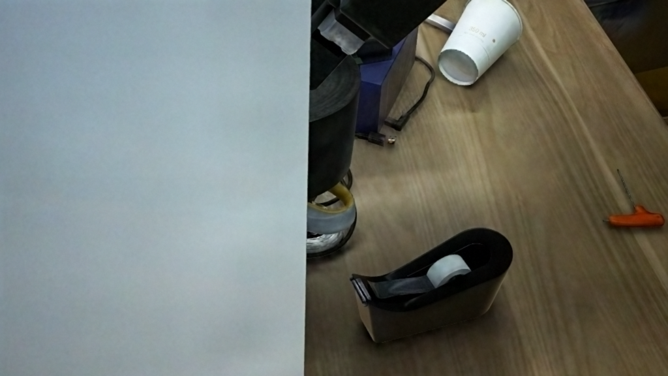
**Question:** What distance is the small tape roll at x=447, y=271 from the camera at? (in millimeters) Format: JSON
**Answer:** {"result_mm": 747}

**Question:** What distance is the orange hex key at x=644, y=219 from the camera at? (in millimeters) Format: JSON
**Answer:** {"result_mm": 882}

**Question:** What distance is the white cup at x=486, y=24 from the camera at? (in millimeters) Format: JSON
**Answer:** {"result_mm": 1041}

